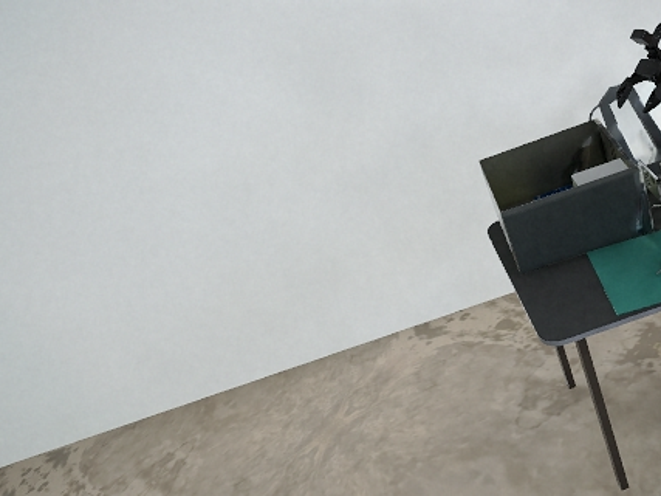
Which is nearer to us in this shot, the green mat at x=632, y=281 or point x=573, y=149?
green mat at x=632, y=281
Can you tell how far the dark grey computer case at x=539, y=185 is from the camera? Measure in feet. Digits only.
8.8
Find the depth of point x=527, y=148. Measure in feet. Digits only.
8.6
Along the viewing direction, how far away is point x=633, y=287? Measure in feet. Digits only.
7.0
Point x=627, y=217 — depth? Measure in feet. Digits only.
7.5
